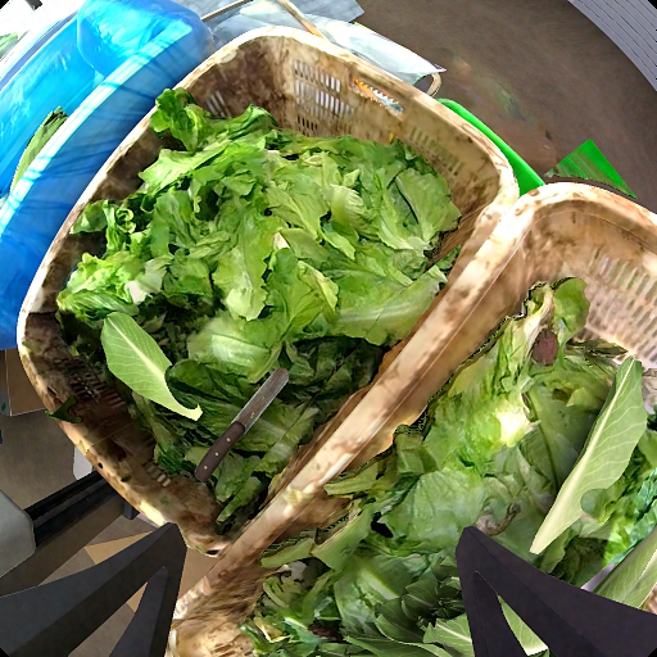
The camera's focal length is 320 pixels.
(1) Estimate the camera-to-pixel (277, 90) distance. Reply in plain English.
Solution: 470 mm or so.
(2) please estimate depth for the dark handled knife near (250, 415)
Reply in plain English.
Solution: Its depth is about 358 mm.
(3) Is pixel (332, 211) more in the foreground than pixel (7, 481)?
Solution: Yep
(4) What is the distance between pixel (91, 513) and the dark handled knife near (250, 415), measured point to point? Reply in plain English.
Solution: Close to 554 mm.
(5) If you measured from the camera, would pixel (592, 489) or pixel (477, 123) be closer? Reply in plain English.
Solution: Pixel (592, 489) sits closer.
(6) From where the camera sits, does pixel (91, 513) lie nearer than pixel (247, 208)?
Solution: Nope
